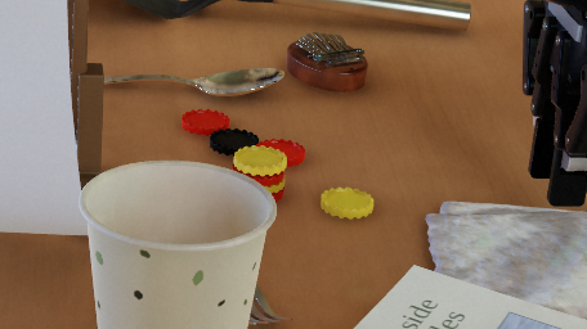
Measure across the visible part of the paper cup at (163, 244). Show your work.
Physical size ≈ 7.7 cm
Opposite edges: (89, 244), (263, 244)
Size in the image = 263 - 89 = 174 px
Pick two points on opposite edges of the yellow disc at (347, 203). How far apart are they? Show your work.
Physical size ≈ 3.2 cm
Opposite edges: (320, 199), (373, 207)
Size in the image = sqrt((373 - 320)^2 + (207 - 199)^2) = 54 px
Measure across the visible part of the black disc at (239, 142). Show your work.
Physical size ≈ 3.2 cm
Opposite edges: (210, 142), (258, 142)
Size in the image = 258 - 210 = 48 px
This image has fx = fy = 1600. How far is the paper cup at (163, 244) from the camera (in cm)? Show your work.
Depth = focal length * physical size / size in the image = 1600 * 7.7 / 174 = 70.8 cm
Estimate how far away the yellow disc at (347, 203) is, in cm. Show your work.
Depth = focal length * physical size / size in the image = 1600 * 3.2 / 54 = 94.8 cm
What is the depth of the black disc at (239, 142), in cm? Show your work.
Depth = focal length * physical size / size in the image = 1600 * 3.2 / 48 = 106.7 cm
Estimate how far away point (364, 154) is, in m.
1.051
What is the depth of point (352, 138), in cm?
107.5
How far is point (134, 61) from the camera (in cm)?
117.7
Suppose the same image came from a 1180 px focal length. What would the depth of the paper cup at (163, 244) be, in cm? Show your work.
Depth = focal length * physical size / size in the image = 1180 * 7.7 / 174 = 52.2 cm
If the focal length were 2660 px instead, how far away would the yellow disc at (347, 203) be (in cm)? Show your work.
Depth = focal length * physical size / size in the image = 2660 * 3.2 / 54 = 157.6 cm
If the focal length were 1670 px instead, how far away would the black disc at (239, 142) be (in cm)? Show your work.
Depth = focal length * physical size / size in the image = 1670 * 3.2 / 48 = 111.3 cm
